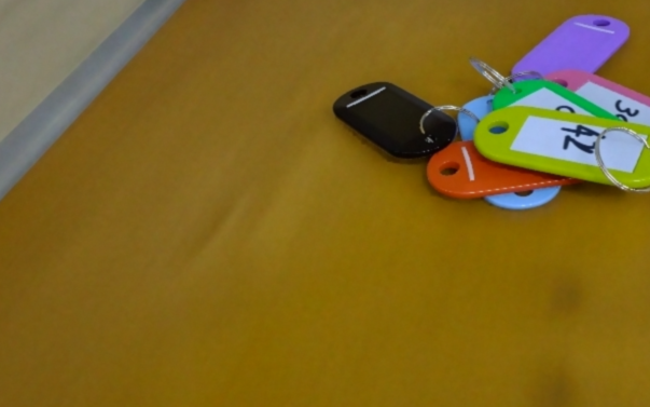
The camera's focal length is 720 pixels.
**Question:** Can you tell how far the blue tag at (536, 199) is from the camera?
A) 7.1 inches
B) 11.0 inches
**Answer:** A)

**Question:** How far from the camera would you say the lime tag at (639, 155) is?
A) 6.7 inches
B) 13.9 inches
**Answer:** A)

**Question:** whats closer to the camera the spot at (110, 289) or the spot at (290, 122)
A) the spot at (110, 289)
B) the spot at (290, 122)
**Answer:** A)

